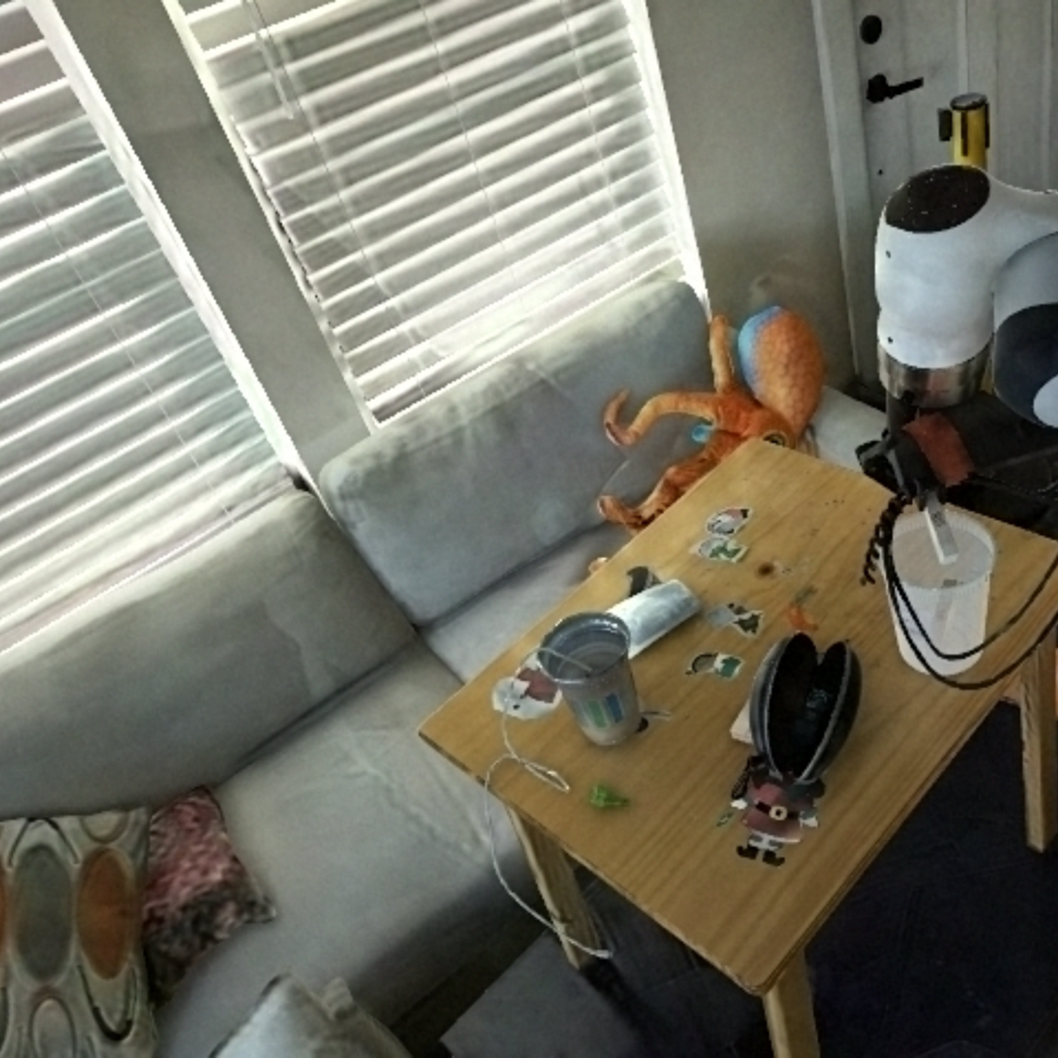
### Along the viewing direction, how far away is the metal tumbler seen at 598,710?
Around 3.5 ft

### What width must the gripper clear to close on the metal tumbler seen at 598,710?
Around 0.3 ft

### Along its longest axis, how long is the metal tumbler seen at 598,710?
Around 0.5 ft

